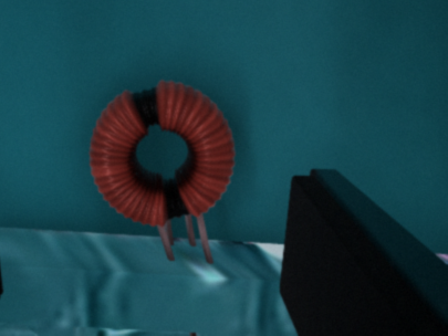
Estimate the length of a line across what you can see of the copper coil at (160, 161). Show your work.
True span ≈ 2.7 cm
Edges: (146, 224), (178, 81)
Span in pixels = √((178 - 146)² + (224 - 81)²) = 147 px
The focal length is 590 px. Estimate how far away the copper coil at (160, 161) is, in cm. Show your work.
Depth = focal length × true span / span in pixels = 590 × 2.7 / 147 = 10.8 cm
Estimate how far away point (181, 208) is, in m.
0.110
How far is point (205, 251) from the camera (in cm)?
11.5
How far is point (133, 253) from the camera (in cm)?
11.7
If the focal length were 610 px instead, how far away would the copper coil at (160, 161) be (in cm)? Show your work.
Depth = focal length × true span / span in pixels = 610 × 2.7 / 147 = 11.2 cm
